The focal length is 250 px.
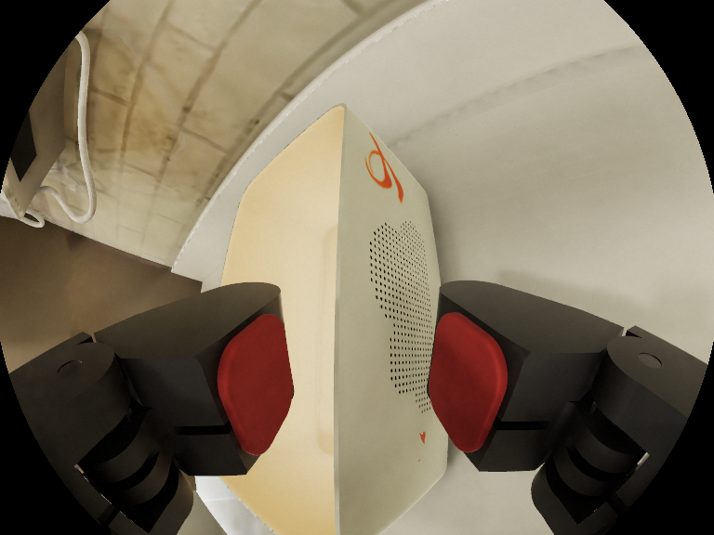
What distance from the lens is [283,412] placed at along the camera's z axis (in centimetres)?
6.2

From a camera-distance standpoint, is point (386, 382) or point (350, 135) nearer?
point (386, 382)

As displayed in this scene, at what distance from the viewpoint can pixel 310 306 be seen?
0.216m

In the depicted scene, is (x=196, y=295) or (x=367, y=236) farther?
(x=367, y=236)

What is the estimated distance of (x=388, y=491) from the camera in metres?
0.067

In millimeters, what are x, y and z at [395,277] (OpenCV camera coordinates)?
(17, 4, 107)

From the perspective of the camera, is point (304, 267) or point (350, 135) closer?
point (350, 135)

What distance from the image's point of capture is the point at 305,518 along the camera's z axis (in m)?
0.074

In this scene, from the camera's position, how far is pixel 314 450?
0.168m

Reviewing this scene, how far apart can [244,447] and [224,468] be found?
1.1 cm

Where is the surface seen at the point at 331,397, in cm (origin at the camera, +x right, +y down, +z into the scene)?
(-2.1, 10.6, 18.5)

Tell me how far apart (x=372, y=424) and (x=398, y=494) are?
1.64 inches

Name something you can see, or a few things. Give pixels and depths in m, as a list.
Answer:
- white power cable (92, 203): 0.129 m

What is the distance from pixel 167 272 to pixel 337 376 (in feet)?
2.153

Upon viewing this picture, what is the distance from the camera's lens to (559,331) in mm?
40

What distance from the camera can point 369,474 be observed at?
0.064 m

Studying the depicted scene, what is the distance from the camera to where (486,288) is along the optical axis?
0.072 meters

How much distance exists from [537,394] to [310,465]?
0.570 ft
